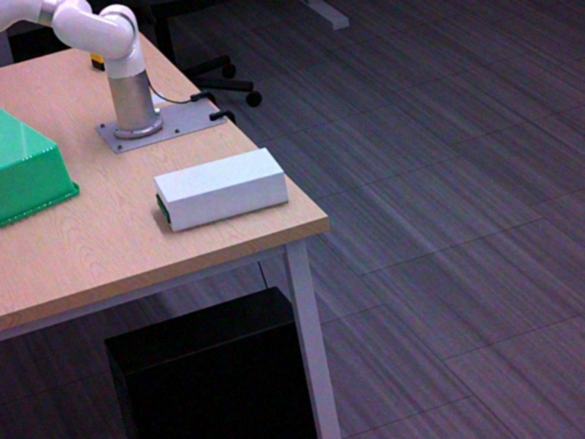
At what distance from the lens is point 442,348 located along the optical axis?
482.9 centimetres

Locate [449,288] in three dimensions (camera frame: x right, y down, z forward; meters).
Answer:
(0.438, 0.193, 5.136)

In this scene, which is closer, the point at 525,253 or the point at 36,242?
the point at 36,242

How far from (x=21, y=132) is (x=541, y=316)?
150.7cm

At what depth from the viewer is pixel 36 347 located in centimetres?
524.0

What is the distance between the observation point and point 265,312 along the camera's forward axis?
421.8 cm

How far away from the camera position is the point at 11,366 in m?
5.164

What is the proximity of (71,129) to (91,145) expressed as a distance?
0.510 feet

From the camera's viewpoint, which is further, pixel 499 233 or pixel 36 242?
pixel 499 233

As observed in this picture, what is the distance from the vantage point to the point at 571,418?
14.464ft

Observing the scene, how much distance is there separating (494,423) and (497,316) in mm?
544

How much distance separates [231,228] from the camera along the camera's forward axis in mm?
3936

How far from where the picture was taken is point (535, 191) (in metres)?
5.623

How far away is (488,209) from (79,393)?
4.625 ft

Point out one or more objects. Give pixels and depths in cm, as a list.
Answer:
- control box [239,177]: 398.7 cm

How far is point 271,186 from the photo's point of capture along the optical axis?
398.1 centimetres

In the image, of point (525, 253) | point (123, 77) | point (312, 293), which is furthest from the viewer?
point (525, 253)

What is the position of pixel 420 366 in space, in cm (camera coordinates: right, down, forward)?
(33.3, 38.0, 476.5)
